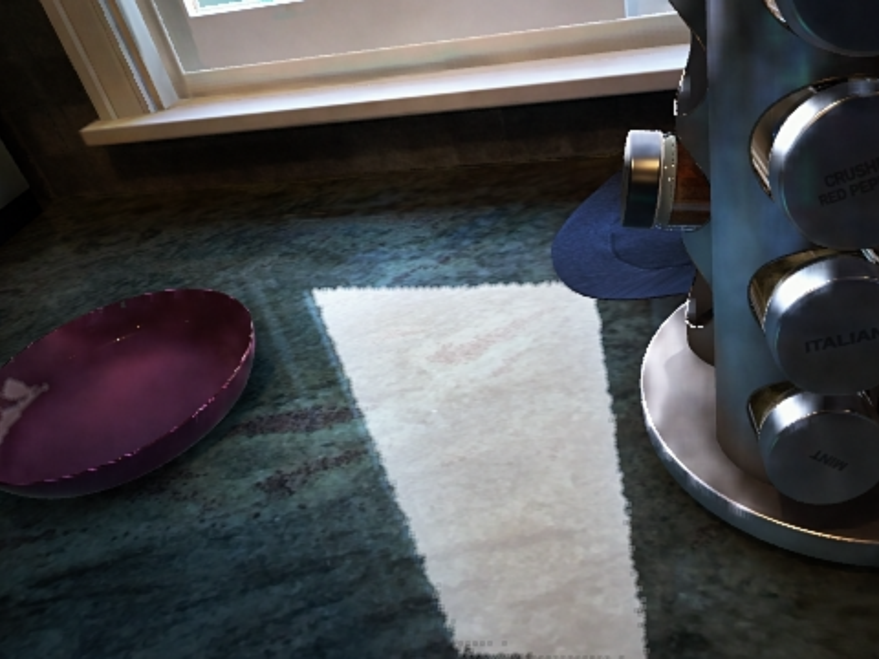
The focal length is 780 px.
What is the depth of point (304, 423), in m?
0.459
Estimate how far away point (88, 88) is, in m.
0.721
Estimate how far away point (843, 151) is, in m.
0.210
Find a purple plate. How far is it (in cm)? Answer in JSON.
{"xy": [52, 392], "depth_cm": 52.8}
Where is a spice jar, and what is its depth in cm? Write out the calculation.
Position in the image: (824, 301)
Endpoints: (813, 250), (865, 389)
Apparent span = sqrt((865 - 813)^2 + (389 - 250)^2) = 148 px
Physical span: about 4.8 cm
Depth = focal length * physical span / apparent span = 780 * 4.8 / 148 = 25.3 cm
